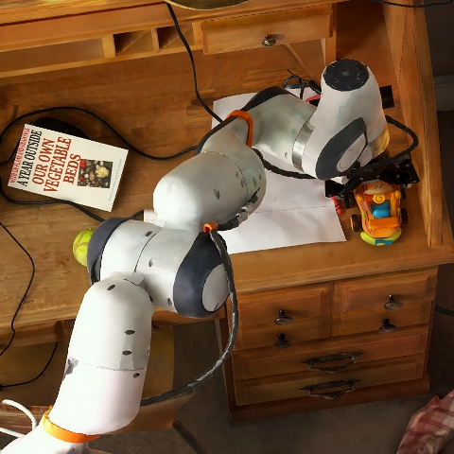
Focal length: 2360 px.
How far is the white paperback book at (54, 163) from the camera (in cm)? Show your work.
True span ≈ 17.8 cm
Opposite edges: (16, 154), (120, 181)
Apparent span = √((120 − 16)² + (181 − 154)²) = 107 px
Distance from the camera = focal length × true span ÷ apparent span = 2360 × 17.8 ÷ 107 = 392.6 cm
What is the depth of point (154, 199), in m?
3.293
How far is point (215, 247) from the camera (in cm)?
323.8
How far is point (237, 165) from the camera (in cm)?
332.7
